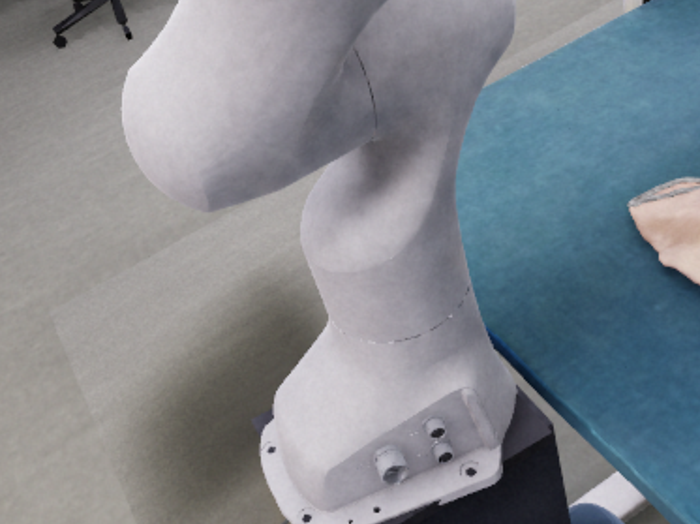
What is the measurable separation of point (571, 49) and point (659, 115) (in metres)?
0.204

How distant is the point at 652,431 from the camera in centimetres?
65.1

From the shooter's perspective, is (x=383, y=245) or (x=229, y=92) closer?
(x=229, y=92)

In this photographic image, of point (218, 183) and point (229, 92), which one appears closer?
point (229, 92)

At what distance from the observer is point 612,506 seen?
1.375 metres

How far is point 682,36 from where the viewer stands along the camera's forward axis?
3.479ft

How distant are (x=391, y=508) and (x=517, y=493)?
12.8cm

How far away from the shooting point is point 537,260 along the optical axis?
2.711 feet

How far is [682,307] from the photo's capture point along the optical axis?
734 millimetres

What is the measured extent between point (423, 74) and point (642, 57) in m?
0.668

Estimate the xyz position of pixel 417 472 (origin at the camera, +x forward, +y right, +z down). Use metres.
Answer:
(0.656, 0.053, 0.164)

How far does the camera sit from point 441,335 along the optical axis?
59.8 centimetres

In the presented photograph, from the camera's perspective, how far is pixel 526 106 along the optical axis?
3.399 ft

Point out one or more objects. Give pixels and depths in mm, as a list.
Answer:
- pink cloth (684, 211): 781 mm

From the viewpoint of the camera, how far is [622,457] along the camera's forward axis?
0.643 meters

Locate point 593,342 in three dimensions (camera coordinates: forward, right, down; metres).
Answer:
(0.731, 0.211, 0.070)

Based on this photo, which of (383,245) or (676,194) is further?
(676,194)

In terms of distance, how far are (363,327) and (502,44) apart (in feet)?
0.695
